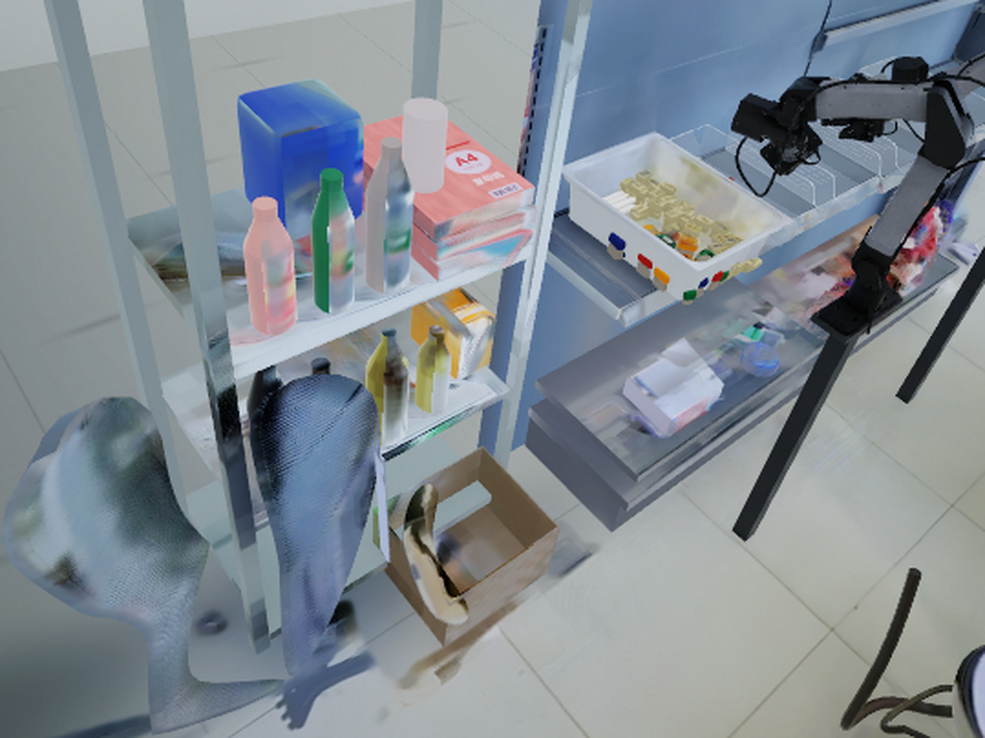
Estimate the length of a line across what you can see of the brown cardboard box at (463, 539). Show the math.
True size ≈ 33.9 cm
Edge pixels: (397, 588), (527, 493)
Apparent size = √((527 - 397)² + (588 - 493)²) = 161 px
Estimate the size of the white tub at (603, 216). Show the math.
True size ≈ 35.8 cm
Edge pixels: (596, 155), (741, 264)
Apparent size = √((741 - 596)² + (264 - 155)²) = 181 px
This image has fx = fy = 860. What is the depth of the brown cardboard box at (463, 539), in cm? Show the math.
Distance = focal length × true size / apparent size = 860 × 33.9 / 161 = 181.1 cm
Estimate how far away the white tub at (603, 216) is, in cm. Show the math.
Distance = focal length × true size / apparent size = 860 × 35.8 / 181 = 170.1 cm
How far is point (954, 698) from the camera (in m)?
1.387
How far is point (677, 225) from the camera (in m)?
1.691
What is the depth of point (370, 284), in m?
1.359
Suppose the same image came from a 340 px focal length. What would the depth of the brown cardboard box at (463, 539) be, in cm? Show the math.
Distance = focal length × true size / apparent size = 340 × 33.9 / 161 = 71.6 cm
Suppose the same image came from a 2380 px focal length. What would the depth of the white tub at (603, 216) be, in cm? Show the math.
Distance = focal length × true size / apparent size = 2380 × 35.8 / 181 = 470.7 cm
